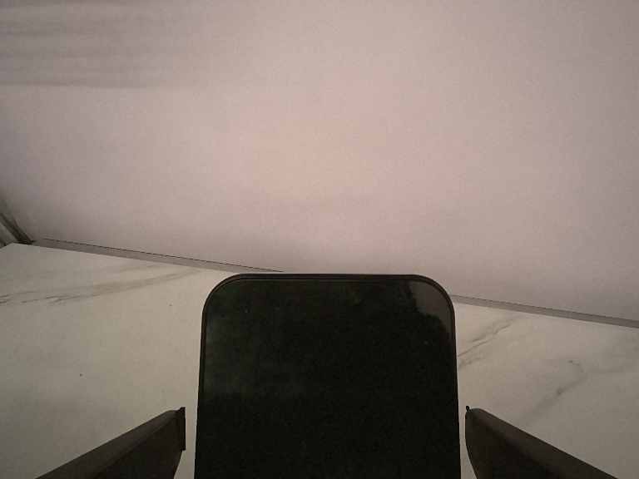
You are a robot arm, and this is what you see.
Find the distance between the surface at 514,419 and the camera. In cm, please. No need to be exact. Approximately 18 cm
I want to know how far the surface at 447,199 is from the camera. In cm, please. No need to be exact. Approximately 22 cm
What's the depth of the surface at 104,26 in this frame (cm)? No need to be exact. Approximately 19 cm
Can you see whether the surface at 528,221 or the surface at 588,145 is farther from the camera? The surface at 528,221
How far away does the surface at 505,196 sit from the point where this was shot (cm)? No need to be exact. Approximately 21 cm
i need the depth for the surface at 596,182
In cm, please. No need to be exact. Approximately 19 cm
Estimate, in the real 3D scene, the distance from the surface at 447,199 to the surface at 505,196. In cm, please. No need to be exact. Approximately 5 cm
